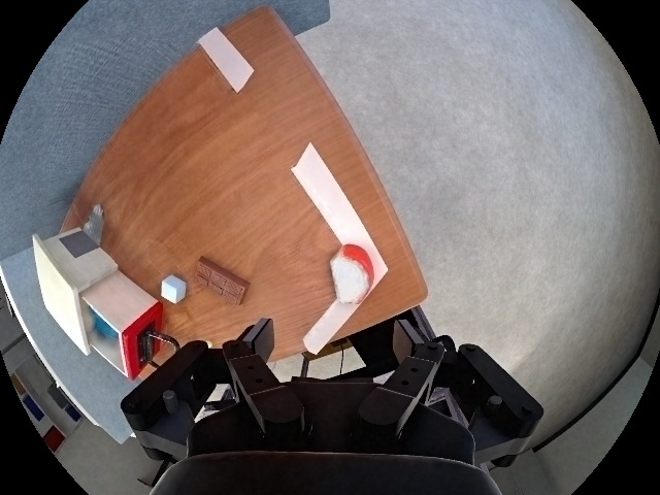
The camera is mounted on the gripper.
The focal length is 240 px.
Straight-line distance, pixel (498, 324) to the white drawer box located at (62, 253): 1.620 m.
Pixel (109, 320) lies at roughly 0.197 m from the camera.
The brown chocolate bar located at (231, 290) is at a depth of 0.250 m.
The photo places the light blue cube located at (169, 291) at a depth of 0.244 m.
